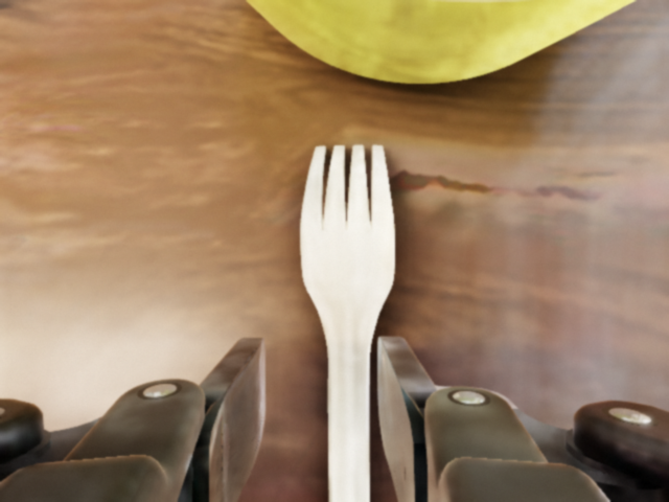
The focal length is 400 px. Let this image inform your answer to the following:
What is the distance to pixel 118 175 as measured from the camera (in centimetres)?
12.7

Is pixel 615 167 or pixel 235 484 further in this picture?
pixel 615 167

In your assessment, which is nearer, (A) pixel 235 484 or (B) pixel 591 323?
(A) pixel 235 484

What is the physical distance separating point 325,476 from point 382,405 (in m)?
0.03

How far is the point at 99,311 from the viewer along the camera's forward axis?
0.385 feet

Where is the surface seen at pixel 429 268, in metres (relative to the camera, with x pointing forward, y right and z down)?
(0.118, 0.028, 0.005)

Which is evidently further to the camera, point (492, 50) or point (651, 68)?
point (651, 68)

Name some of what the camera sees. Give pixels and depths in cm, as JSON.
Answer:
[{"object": "utensil", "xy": [346, 309], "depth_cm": 10.6}]

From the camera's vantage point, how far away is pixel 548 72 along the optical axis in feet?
0.43

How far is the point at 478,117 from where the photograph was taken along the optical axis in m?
0.13

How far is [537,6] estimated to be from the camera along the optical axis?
0.07 meters

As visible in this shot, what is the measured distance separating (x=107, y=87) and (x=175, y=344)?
0.09 meters

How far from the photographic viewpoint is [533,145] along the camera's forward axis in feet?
0.41

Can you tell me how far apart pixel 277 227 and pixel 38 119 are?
89 millimetres

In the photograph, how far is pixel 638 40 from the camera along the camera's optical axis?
0.13 meters

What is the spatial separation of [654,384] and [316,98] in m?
0.13

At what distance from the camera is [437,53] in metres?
0.09

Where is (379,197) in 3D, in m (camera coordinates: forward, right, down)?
(0.110, 0.013, -0.015)
